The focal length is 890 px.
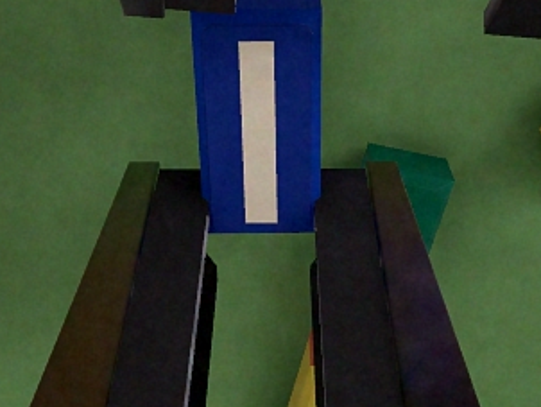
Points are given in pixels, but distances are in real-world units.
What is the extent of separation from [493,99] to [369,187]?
5.8 centimetres

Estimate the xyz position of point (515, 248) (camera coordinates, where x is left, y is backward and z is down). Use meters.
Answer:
(-0.050, -0.184, 0.009)

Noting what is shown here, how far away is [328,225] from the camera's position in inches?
4.49

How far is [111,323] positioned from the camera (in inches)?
3.84

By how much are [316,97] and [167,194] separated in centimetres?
2.5

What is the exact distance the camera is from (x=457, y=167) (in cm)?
17.5

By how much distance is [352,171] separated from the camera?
0.410 ft

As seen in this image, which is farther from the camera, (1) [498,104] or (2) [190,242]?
(1) [498,104]

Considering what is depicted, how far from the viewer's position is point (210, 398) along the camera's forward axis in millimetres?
203

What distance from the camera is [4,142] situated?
6.78 inches

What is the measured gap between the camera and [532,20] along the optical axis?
0.09m

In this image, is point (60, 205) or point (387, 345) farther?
point (60, 205)

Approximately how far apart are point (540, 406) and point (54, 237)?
0.375ft

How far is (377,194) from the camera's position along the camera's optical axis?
0.12 meters

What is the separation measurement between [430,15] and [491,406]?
0.09 m

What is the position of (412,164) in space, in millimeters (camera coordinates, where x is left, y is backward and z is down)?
(-27, -168, -7)
